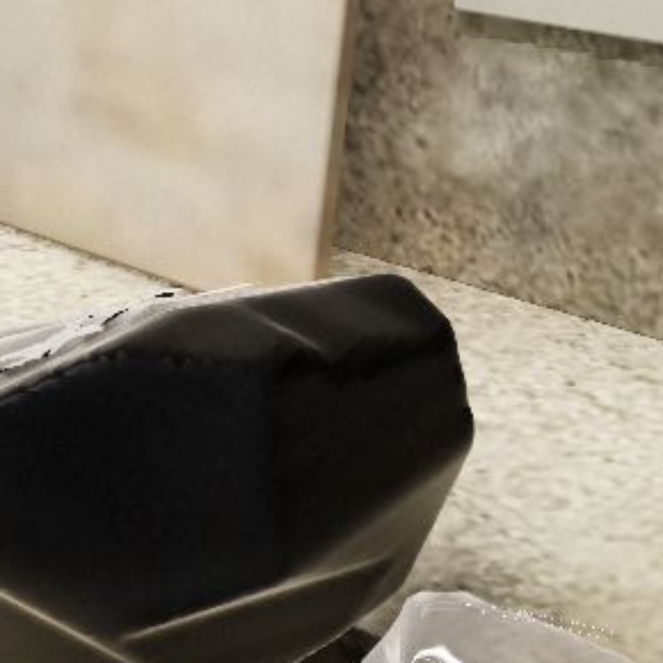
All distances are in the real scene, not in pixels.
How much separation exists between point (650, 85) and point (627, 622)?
0.824 feet

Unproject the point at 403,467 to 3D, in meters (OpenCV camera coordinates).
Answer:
(0.020, 0.037, 0.330)

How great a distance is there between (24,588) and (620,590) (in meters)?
0.242

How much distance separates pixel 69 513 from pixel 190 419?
36 millimetres

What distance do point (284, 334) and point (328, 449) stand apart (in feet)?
0.105

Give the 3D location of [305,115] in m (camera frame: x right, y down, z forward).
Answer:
(-0.012, -0.102, 0.570)

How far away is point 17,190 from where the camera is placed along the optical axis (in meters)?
0.689

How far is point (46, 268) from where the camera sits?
665mm

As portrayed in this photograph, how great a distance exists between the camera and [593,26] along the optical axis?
545 mm

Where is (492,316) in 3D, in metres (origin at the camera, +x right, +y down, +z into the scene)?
(0.084, -0.008, 0.623)

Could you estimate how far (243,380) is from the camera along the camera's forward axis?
0.282m

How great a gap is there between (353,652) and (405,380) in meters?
0.135

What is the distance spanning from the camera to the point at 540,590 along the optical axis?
0.446 metres

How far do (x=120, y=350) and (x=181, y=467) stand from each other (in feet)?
0.102

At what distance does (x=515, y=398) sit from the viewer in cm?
55.7

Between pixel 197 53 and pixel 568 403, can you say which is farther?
pixel 197 53

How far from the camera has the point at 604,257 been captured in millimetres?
600

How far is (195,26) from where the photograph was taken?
1.939 ft

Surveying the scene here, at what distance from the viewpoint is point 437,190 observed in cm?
63.7
